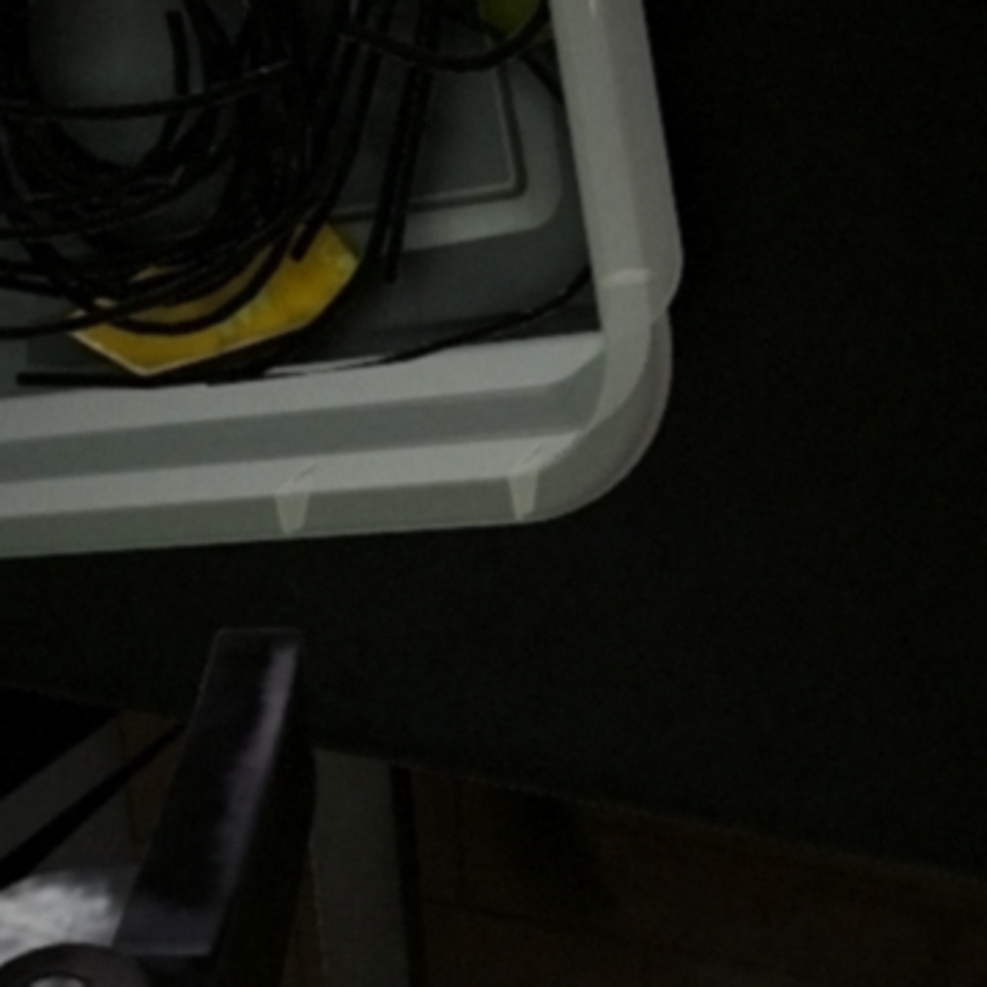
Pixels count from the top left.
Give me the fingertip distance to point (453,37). ~14.7 in
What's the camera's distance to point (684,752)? ~21.9 in
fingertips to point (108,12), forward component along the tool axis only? ~16.1 in
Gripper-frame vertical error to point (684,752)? Down: 11.0 in
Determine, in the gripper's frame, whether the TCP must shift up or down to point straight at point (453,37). Down
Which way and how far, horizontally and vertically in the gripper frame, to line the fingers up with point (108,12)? Left: 6.5 in; down: 1.9 in
